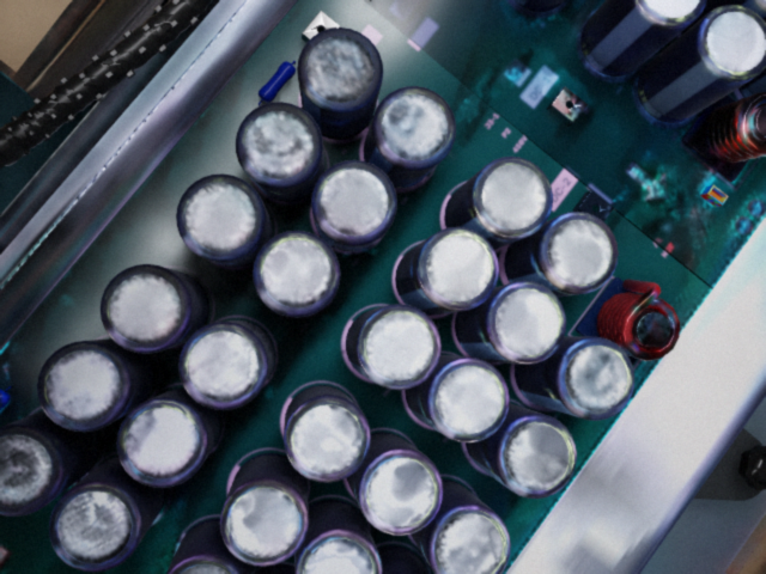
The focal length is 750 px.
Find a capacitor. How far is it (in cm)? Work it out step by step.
Position in the image: (512, 309)
Endpoints: (510, 283), (510, 363)
Apparent size = 363 - 283 = 80 px
Real size ≈ 3.3 cm
Depth = focal length · real size / apparent size = 750 · 3.3 / 80 = 30.9 cm
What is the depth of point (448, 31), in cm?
37.7
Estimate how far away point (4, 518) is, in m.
0.34
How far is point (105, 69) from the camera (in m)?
0.16
